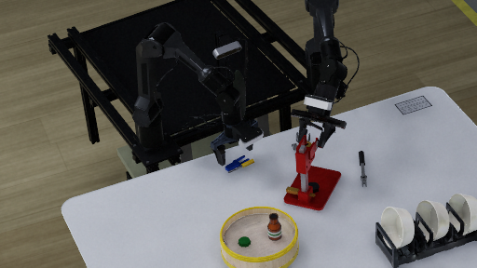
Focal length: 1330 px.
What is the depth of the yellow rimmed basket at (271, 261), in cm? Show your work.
Physical size ~ 21.5 cm
Opposite edges: (219, 237), (297, 237)
Size in the image = 297 - 219 = 78 px
Distance from the camera = focal length * physical size / size in the image = 1330 * 21.5 / 78 = 366.6 cm
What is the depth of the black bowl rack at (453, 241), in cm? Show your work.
Physical size ~ 12.1 cm
Opposite edges: (417, 212), (432, 254)
Size in the image = sqrt((432 - 417)**2 + (254 - 212)**2) = 45 px
Distance from the camera = focal length * physical size / size in the image = 1330 * 12.1 / 45 = 357.6 cm
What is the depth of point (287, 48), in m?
4.446
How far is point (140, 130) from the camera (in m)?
3.992
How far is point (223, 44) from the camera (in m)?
3.985
